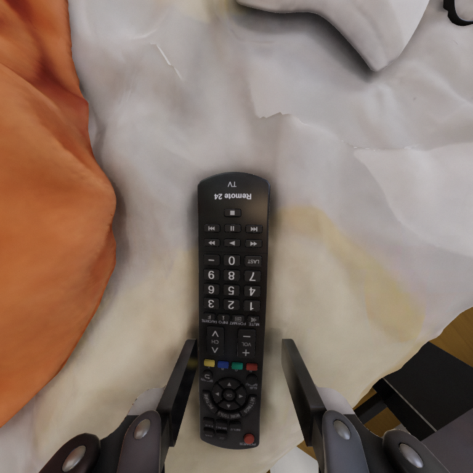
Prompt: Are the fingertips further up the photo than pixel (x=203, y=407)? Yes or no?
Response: Yes.

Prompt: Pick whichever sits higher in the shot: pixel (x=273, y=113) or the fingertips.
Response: Pixel (x=273, y=113).

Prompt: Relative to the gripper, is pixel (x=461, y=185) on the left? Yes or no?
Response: No.

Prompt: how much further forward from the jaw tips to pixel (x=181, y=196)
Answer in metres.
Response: 0.011

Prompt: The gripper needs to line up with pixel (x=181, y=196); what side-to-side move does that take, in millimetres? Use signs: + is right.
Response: -41

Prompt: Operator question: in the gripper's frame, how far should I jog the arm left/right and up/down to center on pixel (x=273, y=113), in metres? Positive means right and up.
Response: [0.025, 0.165]

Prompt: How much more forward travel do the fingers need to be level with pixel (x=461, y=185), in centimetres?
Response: 2.3

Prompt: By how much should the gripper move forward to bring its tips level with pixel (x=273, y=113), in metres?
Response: 0.019

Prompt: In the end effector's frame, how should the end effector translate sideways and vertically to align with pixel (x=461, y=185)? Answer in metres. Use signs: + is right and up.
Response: [0.174, 0.117]

